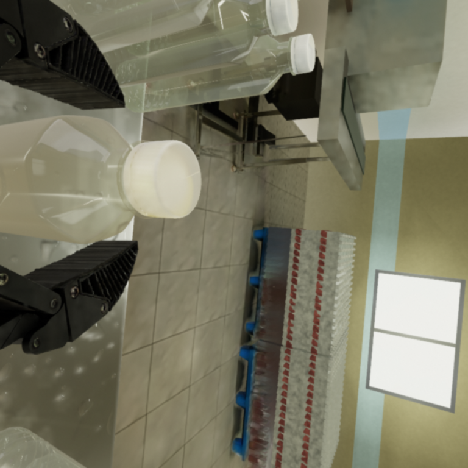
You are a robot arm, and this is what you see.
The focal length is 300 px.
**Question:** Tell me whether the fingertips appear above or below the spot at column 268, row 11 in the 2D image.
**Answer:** Below

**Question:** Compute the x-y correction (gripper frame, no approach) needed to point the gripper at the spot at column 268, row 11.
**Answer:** Right 9.0cm, up 11.1cm

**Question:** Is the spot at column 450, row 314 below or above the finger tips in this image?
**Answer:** Below

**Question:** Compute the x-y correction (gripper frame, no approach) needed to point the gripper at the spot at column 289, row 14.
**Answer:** Right 10.5cm, up 10.9cm

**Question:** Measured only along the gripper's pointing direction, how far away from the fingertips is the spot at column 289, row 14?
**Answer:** 5.7cm

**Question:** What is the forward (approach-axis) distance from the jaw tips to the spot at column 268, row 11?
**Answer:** 5.5cm

